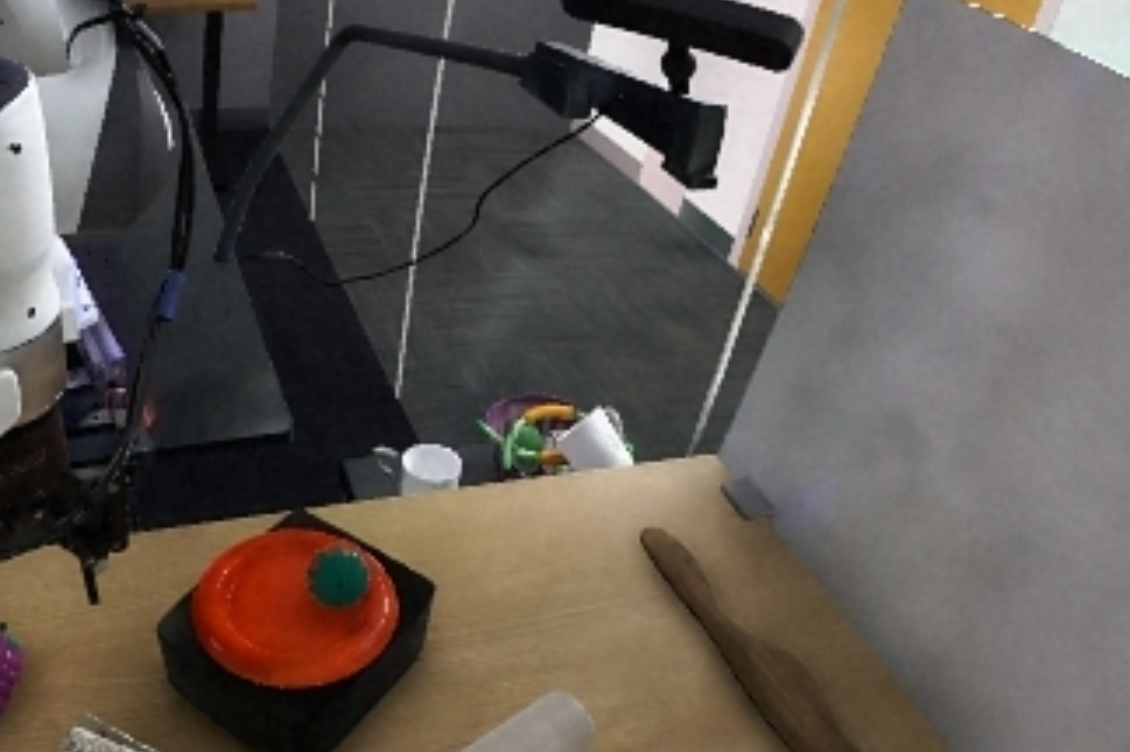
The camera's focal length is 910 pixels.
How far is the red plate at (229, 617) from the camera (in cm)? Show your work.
Real size ≈ 14.4 cm
Edge pixels: (193, 608), (397, 608)
Size in pixels = 397 − 193 = 204 px
Depth = focal length × real size / size in pixels = 910 × 14.4 / 204 = 64.2 cm
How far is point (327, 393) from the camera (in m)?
2.251
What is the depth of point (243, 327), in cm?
110.1
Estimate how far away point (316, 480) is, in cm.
199.5
